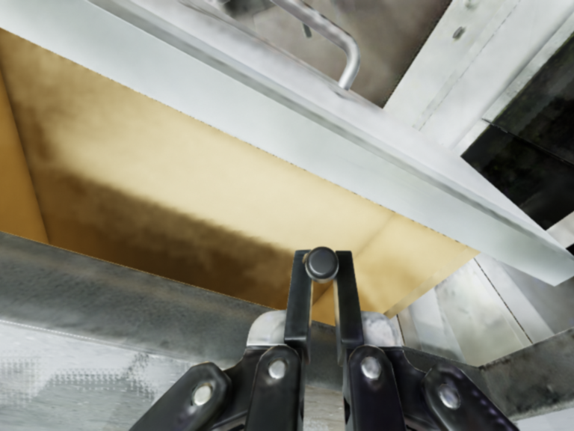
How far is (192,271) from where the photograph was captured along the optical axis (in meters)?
0.351

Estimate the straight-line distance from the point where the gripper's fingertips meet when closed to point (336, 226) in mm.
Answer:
170

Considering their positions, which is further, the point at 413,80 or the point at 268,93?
the point at 413,80

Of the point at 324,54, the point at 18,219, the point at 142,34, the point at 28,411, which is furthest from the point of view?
the point at 324,54

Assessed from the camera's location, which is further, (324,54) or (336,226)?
(324,54)

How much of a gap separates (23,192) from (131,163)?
4.83 inches

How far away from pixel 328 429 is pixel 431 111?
0.555 metres

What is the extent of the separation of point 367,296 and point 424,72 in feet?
1.891

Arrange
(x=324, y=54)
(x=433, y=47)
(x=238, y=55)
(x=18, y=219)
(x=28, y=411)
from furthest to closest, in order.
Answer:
(x=324, y=54)
(x=433, y=47)
(x=18, y=219)
(x=28, y=411)
(x=238, y=55)

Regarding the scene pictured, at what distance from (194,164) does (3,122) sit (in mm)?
152

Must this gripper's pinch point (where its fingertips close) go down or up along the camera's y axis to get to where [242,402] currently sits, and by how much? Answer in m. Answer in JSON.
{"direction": "down", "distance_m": 0.027}

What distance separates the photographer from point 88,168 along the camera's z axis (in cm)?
26.5

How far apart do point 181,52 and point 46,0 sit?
0.036 meters

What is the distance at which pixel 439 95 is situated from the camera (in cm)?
43.3

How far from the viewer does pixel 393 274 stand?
0.209 metres

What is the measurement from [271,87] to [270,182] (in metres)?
0.150

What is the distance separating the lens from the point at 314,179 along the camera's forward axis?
23.3cm

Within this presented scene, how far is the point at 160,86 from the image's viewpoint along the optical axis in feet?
0.285

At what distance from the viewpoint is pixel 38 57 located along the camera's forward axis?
20.7cm

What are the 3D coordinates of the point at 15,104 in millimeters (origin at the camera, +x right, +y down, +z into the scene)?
(-224, -94, 234)

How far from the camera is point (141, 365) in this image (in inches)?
4.97

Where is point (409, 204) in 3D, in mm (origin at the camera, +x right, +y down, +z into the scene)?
(58, -5, 100)

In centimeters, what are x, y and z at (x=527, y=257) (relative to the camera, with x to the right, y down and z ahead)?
(13.3, 2.3, 10.8)

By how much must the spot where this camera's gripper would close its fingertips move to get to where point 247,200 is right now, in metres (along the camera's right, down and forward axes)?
(-0.055, -0.037, 0.160)

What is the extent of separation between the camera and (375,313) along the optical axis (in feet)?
0.242

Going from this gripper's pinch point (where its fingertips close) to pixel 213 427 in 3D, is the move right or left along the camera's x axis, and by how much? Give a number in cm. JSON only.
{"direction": "left", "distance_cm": 3.4}

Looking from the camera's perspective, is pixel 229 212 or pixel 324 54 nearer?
pixel 229 212
